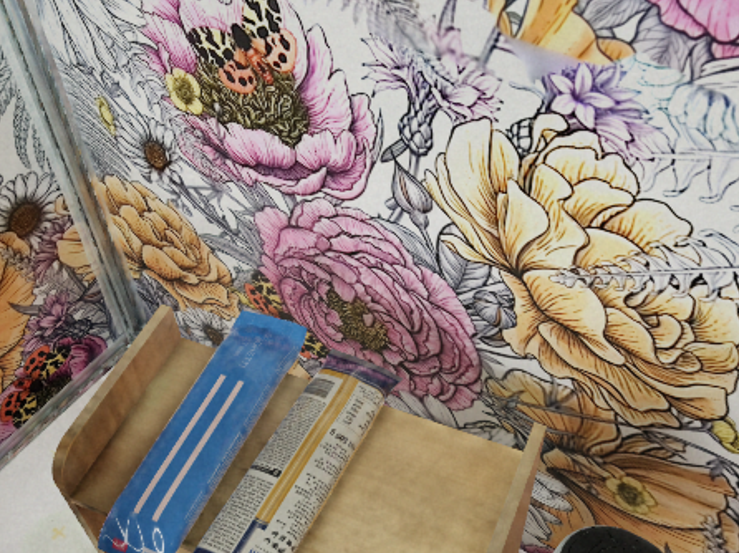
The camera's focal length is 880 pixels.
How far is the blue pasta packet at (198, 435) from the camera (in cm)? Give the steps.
Physical size ≈ 7.2 cm
Endpoints: (170, 418), (235, 458)
Size in the image = √((235 - 170)² + (458 - 418)²) = 76 px
Depth = focal length · physical size / size in the image = 880 · 7.2 / 76 = 83.4 cm
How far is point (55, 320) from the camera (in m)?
1.387
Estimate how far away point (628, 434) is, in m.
0.904
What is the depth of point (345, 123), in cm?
86.5
